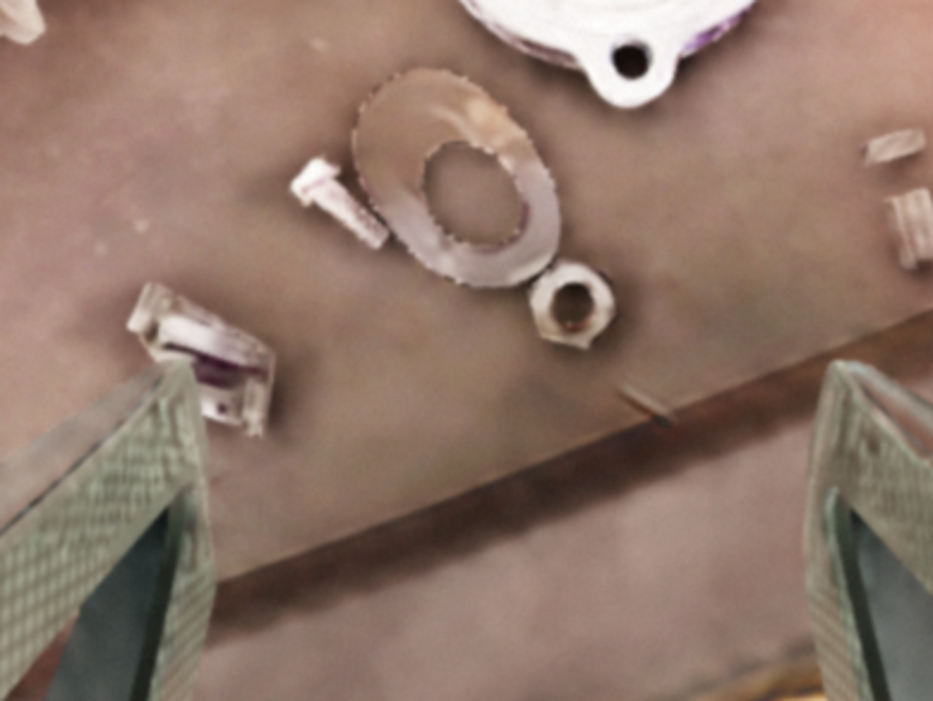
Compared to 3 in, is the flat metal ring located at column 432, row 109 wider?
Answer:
nope
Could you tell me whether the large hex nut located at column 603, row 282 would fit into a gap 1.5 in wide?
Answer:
yep
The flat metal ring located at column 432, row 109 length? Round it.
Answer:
approx. 2 in
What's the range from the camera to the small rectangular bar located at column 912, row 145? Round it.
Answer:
approx. 8 in
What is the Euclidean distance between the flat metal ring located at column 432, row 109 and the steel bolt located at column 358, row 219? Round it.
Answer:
approx. 1 in
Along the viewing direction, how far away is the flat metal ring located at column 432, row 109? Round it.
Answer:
approx. 9 in
